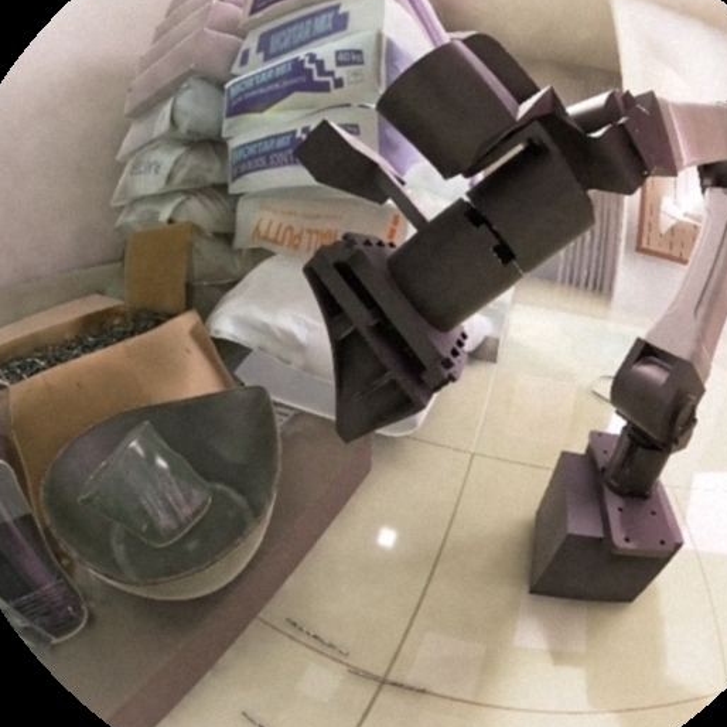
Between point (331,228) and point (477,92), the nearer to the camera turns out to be point (477,92).
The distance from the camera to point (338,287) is 0.164 metres.
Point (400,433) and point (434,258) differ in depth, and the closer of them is point (434,258).
